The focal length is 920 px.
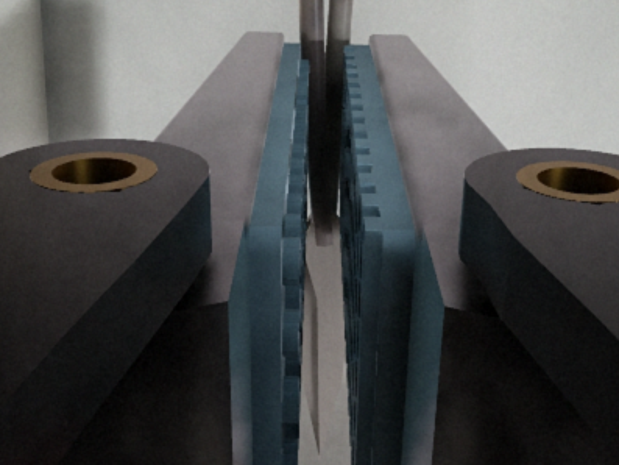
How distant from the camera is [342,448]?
0.471 feet

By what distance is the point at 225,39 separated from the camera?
15.5 cm

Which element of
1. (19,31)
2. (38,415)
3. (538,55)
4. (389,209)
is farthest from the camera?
(538,55)

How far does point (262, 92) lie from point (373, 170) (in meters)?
0.020

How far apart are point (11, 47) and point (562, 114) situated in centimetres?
10.0

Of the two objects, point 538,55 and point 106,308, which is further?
point 538,55

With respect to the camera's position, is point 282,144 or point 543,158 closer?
point 543,158

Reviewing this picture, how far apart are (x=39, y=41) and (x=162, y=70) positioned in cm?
2.0

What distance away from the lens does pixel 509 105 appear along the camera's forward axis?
0.171m

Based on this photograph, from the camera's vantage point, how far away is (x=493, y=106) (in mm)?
171

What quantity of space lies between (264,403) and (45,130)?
0.107m

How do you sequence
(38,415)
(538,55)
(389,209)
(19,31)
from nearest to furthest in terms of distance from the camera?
(38,415) → (389,209) → (19,31) → (538,55)

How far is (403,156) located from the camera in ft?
0.218

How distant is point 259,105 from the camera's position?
79mm

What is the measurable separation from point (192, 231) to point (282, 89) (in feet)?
0.156

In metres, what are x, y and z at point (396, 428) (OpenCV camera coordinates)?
(0.006, 0.013, 0.060)

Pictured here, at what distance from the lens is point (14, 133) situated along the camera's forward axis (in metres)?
0.132

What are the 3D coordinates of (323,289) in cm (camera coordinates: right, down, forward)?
(0.2, 0.7, 12.0)

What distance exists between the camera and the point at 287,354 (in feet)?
0.197

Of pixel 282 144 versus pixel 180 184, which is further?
pixel 282 144

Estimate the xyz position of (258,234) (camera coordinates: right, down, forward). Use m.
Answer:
(-0.003, 0.000, 0.055)

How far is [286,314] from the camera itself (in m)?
0.060

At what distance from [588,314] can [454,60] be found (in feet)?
0.454
